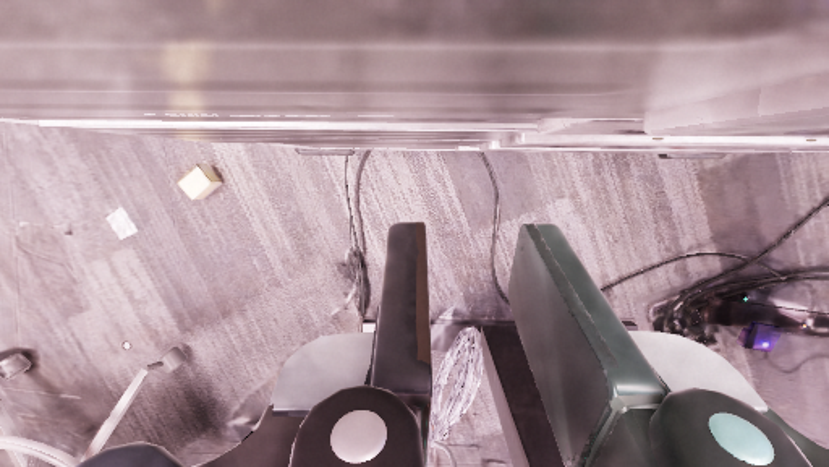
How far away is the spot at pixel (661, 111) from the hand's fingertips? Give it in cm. 4.6 centimeters
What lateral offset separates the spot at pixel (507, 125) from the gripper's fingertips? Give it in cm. right: 3.0 centimeters
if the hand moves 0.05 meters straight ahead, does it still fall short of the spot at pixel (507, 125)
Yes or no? yes
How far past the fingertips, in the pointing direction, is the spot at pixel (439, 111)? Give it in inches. 0.5 inches
